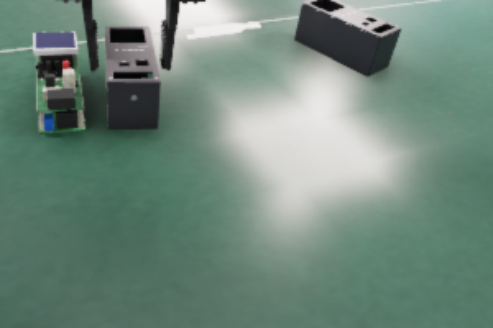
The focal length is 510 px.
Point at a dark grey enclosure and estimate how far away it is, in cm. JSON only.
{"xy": [130, 48], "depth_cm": 42.0}
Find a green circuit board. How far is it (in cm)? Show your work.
Pixel: (63, 117)
Edges: (36, 83), (80, 80)
Apparent span = √((80 - 36)² + (83 - 80)²) = 44 px
Physical span ≈ 3.4 cm
Depth = focal length · physical span / apparent span = 510 · 3.4 / 44 = 39.4 cm
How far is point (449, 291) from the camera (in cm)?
30.8
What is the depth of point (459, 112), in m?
0.47
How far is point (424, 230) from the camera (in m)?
0.35
